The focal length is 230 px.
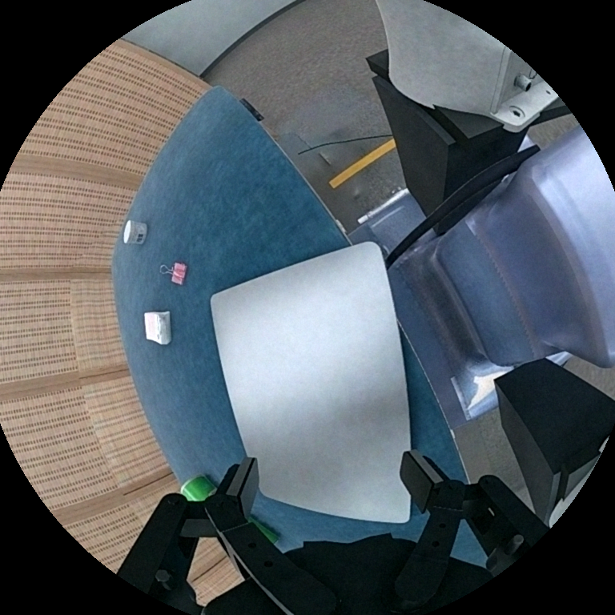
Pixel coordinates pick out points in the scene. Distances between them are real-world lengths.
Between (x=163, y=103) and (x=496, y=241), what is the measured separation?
3.830 ft

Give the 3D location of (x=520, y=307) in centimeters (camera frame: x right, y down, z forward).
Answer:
(30.1, 0.1, 21.9)

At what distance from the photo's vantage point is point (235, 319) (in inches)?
9.73

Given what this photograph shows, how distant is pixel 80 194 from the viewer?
0.49 meters

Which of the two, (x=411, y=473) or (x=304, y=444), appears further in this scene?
(x=304, y=444)

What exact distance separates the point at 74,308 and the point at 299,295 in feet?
3.68

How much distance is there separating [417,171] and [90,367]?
1.23 metres

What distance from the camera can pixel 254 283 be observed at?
23.3 centimetres

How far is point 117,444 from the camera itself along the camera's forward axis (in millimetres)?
552

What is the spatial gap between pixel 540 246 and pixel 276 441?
0.34 m

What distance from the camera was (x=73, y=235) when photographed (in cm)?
56.7

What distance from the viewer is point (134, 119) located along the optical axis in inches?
18.95

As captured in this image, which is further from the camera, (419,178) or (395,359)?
(419,178)

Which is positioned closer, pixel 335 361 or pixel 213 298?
pixel 335 361

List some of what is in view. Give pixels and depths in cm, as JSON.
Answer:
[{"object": "silver laptop", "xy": [316, 379], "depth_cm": 19.9}]

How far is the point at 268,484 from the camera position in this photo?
0.796ft

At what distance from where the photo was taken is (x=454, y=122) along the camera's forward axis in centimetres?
11.7

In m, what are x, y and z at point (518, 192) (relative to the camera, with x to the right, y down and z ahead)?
(0.182, -0.099, 0.116)
